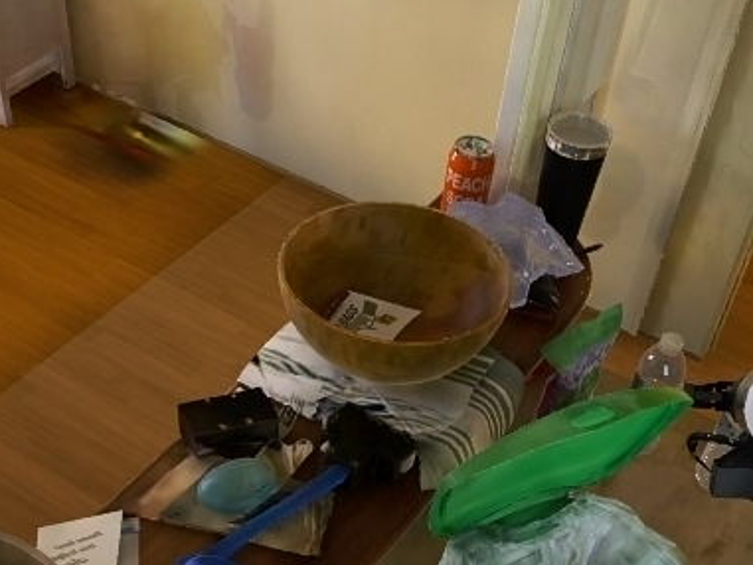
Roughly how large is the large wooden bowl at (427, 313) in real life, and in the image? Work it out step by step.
Actual size ~ 27.7 cm
Edges: (280, 293), (513, 293)
Size in pixels = 513 - 280 = 233 px
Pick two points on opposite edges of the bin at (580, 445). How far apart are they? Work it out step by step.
Actual size ~ 28.6 cm
Edges: (428, 528), (691, 397)
Size in pixels = sqrt((691 - 428)**2 + (528 - 397)**2) = 294 px
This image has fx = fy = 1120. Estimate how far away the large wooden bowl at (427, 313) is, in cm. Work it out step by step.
Distance from the camera = focal length * actual size / size in pixels = 1120 * 27.7 / 233 = 133.2 cm
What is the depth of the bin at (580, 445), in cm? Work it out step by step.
Distance from the camera = focal length * actual size / size in pixels = 1120 * 28.6 / 294 = 109.0 cm
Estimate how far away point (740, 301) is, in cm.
321.1
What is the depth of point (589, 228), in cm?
296.7
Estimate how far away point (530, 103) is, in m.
1.501
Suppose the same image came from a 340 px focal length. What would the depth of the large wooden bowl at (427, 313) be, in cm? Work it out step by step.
Distance from the camera = focal length * actual size / size in pixels = 340 * 27.7 / 233 = 40.4 cm
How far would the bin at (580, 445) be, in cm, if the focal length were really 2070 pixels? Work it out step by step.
Distance from the camera = focal length * actual size / size in pixels = 2070 * 28.6 / 294 = 201.4 cm
